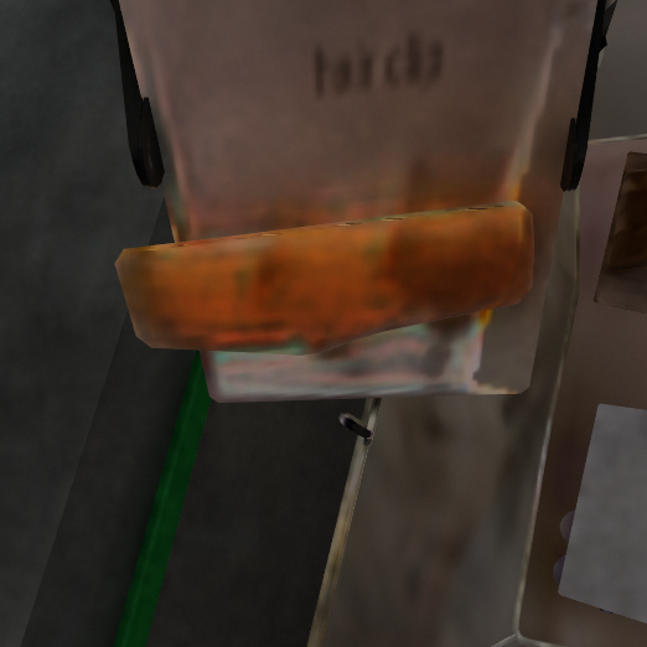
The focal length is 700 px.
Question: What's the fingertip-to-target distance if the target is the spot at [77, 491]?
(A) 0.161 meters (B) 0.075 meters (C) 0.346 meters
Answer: A

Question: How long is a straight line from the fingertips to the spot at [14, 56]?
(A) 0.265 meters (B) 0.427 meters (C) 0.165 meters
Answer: A

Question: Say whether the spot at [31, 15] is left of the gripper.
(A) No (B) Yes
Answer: B

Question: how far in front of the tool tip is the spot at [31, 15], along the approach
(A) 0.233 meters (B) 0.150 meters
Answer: A

